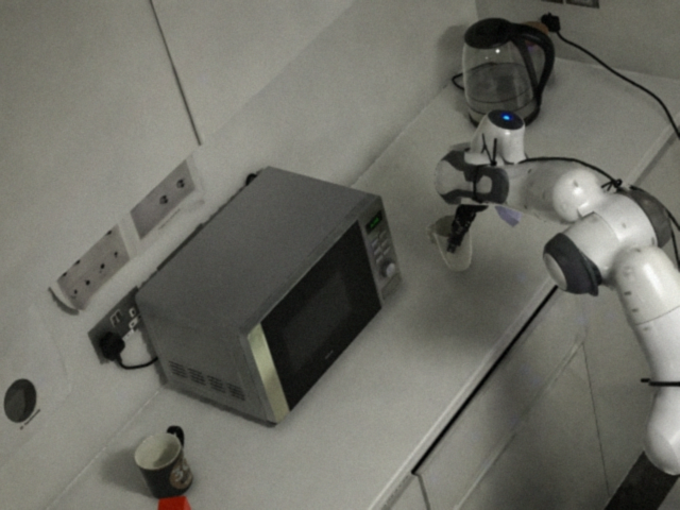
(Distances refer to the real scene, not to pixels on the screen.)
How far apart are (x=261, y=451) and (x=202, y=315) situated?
0.29m

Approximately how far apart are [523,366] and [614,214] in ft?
2.25

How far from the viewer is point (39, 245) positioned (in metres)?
2.38

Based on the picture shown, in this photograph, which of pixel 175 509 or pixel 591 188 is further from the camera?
pixel 175 509

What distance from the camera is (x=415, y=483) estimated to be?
290.4 cm

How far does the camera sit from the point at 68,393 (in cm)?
275.3

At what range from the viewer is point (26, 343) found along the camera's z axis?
2622 millimetres

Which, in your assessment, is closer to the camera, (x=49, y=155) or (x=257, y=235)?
(x=49, y=155)

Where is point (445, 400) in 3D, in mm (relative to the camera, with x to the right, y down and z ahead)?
(200, 275, 2945)

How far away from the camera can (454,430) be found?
2968 mm

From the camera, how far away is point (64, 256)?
242.8 cm

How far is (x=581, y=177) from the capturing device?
254.4 centimetres

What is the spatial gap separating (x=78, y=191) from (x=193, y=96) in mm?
283

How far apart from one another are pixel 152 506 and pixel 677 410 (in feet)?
3.36

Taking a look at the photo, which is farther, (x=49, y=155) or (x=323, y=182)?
(x=323, y=182)

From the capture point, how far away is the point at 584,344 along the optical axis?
11.037 feet

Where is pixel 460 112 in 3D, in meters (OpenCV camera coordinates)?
(0.283, -0.336, 3.651)
